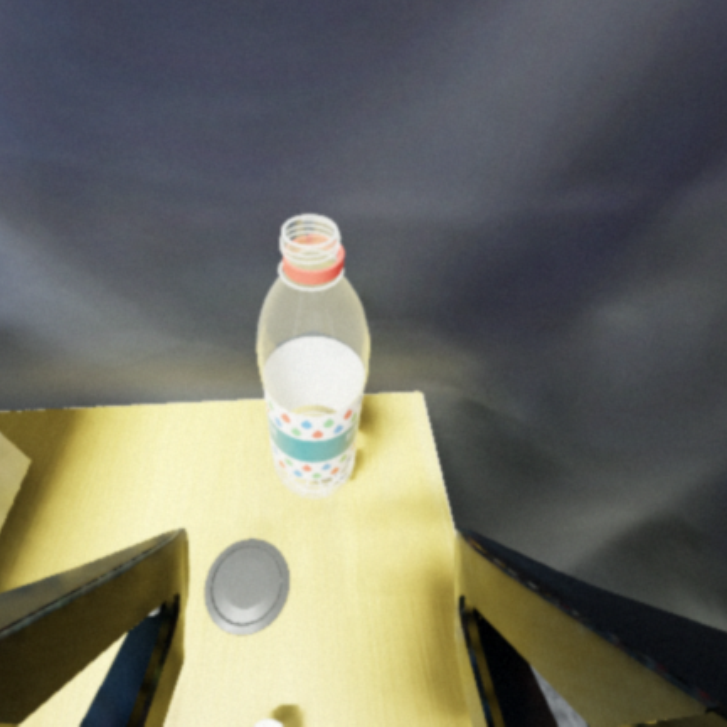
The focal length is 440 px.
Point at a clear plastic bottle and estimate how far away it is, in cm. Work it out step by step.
Location: (305, 387)
Opposite edges: (257, 356), (368, 356)
Size in the image = 368 - 257 = 111 px
Real size ≈ 6.0 cm
Depth = focal length × real size / size in the image = 440 × 6.0 / 111 = 23.8 cm
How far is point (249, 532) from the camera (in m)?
0.32
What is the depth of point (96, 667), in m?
0.27
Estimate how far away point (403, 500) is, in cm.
34.0
